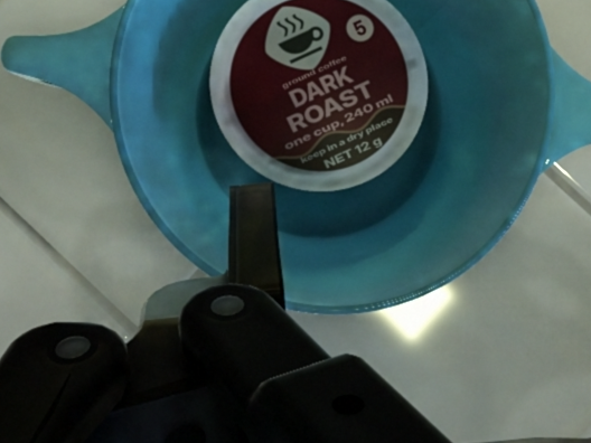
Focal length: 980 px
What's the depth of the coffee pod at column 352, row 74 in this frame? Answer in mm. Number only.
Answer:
224
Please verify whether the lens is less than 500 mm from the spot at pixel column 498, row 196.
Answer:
Yes
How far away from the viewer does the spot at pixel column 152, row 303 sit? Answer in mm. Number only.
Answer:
133
